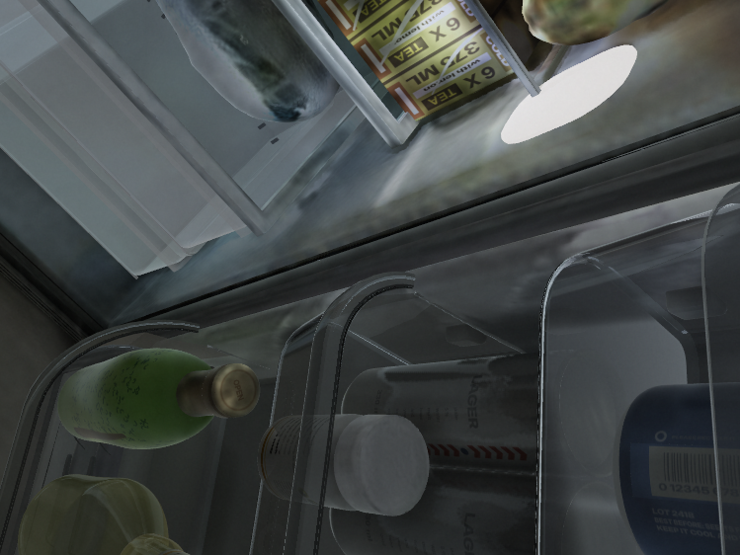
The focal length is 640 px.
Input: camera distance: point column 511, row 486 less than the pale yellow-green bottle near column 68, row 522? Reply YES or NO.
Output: YES
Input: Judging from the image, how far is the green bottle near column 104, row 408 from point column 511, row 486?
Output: 10.5 in
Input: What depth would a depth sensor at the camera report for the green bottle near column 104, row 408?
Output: 16.4 in
